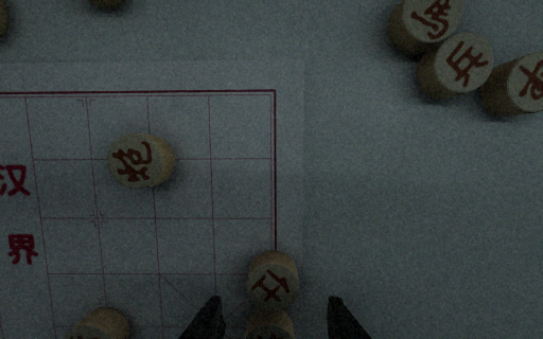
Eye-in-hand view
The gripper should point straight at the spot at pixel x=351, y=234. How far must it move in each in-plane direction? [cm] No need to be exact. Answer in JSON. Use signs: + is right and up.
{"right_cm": 4, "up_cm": 1}
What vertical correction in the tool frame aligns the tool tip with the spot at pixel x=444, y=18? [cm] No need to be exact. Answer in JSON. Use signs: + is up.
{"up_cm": 11}
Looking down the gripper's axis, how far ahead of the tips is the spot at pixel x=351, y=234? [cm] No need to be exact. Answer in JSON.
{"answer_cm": 3}
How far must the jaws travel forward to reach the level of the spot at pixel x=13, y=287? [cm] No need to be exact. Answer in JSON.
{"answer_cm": 2}
